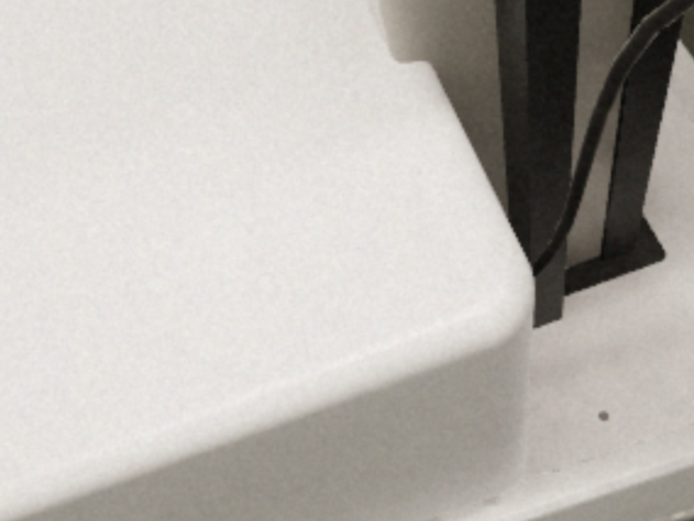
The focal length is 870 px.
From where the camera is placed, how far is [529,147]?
455 millimetres

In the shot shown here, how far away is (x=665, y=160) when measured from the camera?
2.384 ft

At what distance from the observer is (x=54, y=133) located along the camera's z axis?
1.485ft

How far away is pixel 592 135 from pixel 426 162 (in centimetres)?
7.1

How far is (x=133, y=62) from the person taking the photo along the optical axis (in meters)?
0.462

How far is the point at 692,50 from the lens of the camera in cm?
122.8

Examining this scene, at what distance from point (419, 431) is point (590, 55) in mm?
214

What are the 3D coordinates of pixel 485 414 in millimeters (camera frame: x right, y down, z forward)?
(68, 77, 450)

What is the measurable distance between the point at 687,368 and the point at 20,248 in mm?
475

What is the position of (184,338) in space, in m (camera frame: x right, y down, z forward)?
(-0.073, 0.035, 0.385)

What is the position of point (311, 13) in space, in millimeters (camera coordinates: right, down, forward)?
(-19, -129, 450)

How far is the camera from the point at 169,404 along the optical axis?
1.224 feet

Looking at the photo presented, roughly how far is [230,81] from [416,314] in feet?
0.533

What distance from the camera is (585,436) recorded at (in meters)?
0.648

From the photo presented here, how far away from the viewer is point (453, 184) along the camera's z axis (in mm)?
390

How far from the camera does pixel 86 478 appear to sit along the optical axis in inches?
14.58
